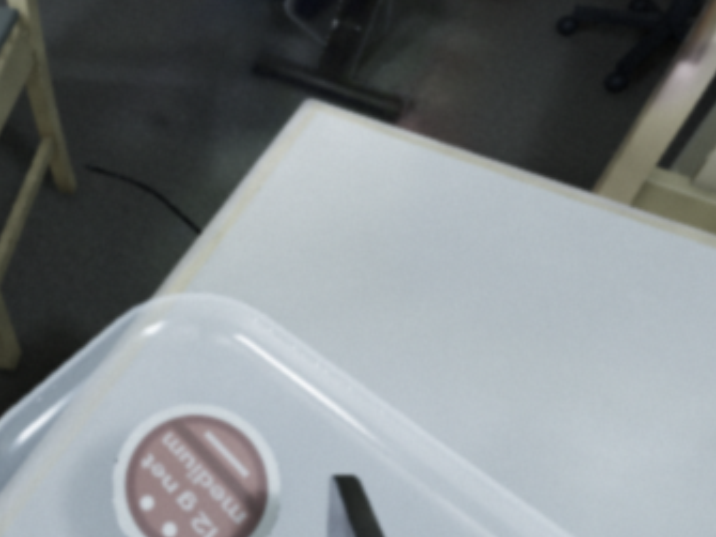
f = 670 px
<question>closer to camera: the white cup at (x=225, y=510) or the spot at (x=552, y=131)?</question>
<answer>It's the white cup at (x=225, y=510).</answer>
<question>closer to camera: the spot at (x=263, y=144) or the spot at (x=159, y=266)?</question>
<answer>It's the spot at (x=159, y=266).</answer>
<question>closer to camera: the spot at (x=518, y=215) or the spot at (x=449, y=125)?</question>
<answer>It's the spot at (x=518, y=215).</answer>
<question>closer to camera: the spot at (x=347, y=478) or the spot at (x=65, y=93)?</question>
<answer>It's the spot at (x=347, y=478).</answer>
